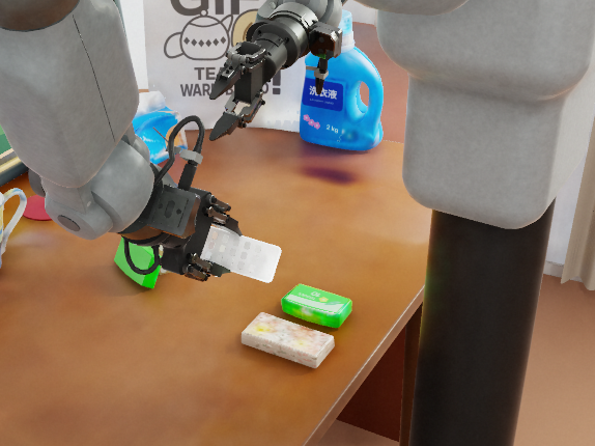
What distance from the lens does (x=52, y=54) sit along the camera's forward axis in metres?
0.625

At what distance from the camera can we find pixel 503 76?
0.823 metres

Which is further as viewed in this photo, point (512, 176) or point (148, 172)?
point (512, 176)

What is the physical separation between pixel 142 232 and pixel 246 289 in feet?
1.353

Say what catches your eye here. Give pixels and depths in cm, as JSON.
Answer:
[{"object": "floral rectangular box", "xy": [264, 329], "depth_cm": 117.3}, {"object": "green tissue pack", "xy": [311, 310], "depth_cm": 121.0}]

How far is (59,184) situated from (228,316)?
0.504 metres

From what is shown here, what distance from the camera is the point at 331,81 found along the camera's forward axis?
163.0 cm

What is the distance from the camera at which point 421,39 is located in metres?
0.841

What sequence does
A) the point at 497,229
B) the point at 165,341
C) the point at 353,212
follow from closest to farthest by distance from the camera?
the point at 497,229 < the point at 165,341 < the point at 353,212

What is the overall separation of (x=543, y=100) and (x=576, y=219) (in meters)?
1.759

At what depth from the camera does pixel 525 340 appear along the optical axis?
1086mm

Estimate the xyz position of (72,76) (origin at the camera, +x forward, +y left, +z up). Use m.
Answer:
(0.646, 0.154, 0.100)

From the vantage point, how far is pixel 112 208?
80.7 cm

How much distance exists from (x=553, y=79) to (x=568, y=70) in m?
0.015

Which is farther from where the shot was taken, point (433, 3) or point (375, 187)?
point (375, 187)

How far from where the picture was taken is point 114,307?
123.8 centimetres

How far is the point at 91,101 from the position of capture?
68.6 cm

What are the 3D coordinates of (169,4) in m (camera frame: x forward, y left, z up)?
(1.632, 0.221, 0.376)
